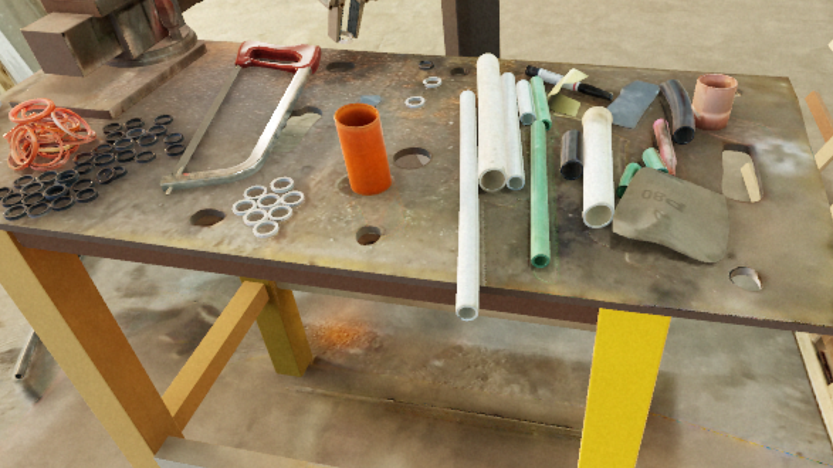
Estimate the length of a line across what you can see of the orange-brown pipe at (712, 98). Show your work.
Actual span: about 7.5 cm
Endpoints: (705, 130), (719, 73)
Apparent span = sqrt((719 - 705)^2 + (130 - 73)^2) = 59 px
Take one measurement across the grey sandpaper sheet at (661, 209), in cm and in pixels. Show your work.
Actual span: about 11.8 cm
Endpoints: (623, 197), (729, 232)
Apparent span = sqrt((729 - 623)^2 + (232 - 197)^2) = 112 px
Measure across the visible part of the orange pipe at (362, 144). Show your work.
Actual span: about 10.2 cm
Endpoints: (353, 103), (375, 194)
Apparent span = sqrt((375 - 353)^2 + (194 - 103)^2) = 94 px
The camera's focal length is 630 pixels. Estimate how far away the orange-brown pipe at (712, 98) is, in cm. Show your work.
Depth = focal length * actual span / apparent span = 630 * 7.5 / 59 = 80.1 cm
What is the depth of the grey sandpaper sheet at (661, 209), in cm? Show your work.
Depth = focal length * actual span / apparent span = 630 * 11.8 / 112 = 66.4 cm
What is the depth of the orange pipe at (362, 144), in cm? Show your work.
Depth = focal length * actual span / apparent span = 630 * 10.2 / 94 = 68.4 cm
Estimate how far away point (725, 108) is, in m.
0.795
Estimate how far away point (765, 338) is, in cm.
158.4
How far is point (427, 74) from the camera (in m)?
0.955
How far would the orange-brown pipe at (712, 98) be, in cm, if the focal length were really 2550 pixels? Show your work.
Depth = focal length * actual span / apparent span = 2550 * 7.5 / 59 = 324.2 cm
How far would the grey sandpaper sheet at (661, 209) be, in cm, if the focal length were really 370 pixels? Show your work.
Depth = focal length * actual span / apparent span = 370 * 11.8 / 112 = 39.0 cm
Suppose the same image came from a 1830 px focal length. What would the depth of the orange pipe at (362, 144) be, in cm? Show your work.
Depth = focal length * actual span / apparent span = 1830 * 10.2 / 94 = 198.6 cm
